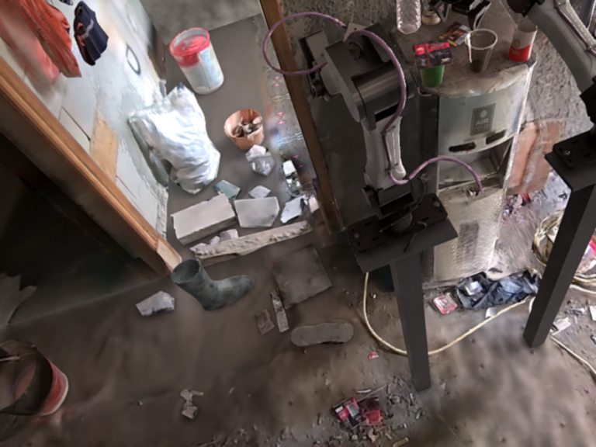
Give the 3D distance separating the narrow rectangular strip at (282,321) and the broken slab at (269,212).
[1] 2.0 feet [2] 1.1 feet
1
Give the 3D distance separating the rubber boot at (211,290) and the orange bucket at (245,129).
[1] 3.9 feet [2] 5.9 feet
1
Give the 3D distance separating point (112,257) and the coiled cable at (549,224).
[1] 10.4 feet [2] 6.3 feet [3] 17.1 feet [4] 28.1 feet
2
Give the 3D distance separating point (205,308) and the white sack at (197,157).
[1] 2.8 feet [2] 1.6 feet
1
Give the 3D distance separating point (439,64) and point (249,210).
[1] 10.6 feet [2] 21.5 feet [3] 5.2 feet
3
